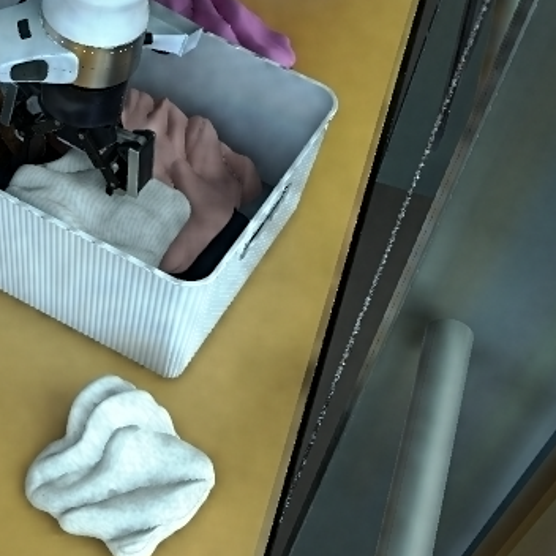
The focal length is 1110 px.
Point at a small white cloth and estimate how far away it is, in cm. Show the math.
Pixel: (135, 479)
Opposite edges: (65, 434), (191, 518)
Span in pixels = √((191 − 65)² + (518 − 434)²) = 151 px
True span ≈ 13.0 cm
Distance from the camera = focal length × true span / span in pixels = 1110 × 13.0 / 151 = 95.6 cm
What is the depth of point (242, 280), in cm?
109.6
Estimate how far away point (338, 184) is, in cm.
121.4
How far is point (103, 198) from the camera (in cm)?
104.1
